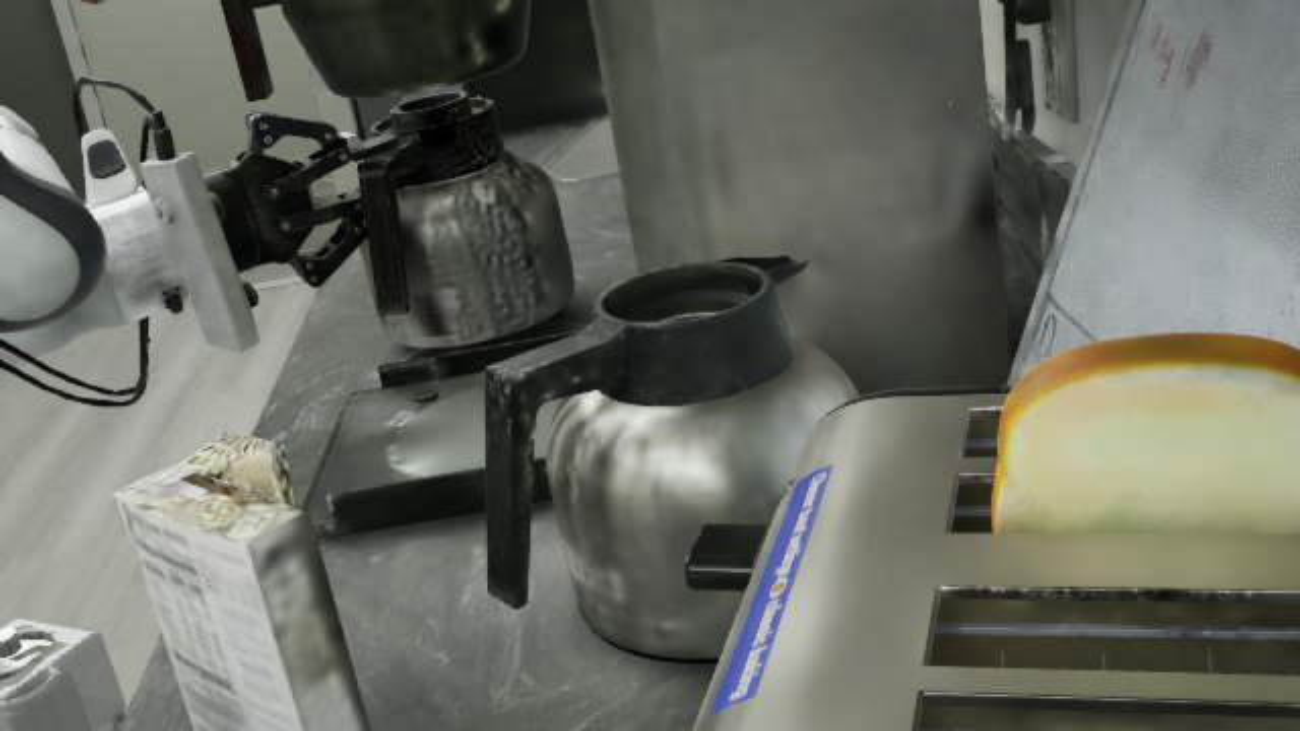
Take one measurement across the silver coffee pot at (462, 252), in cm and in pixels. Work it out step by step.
Actual size ≈ 16.7 cm
Opposite edges: (435, 126), (485, 340)
Apparent size = √((485 − 435)² + (340 − 126)²) = 220 px
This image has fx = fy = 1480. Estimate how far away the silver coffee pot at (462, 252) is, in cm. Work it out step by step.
Distance = focal length × actual size ÷ apparent size = 1480 × 16.7 ÷ 220 = 112.3 cm
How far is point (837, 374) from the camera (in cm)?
73.4
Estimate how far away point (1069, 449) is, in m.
0.414
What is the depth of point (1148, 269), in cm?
69.0
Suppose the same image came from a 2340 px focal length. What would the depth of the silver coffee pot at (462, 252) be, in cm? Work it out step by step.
Distance = focal length × actual size ÷ apparent size = 2340 × 16.7 ÷ 220 = 177.6 cm
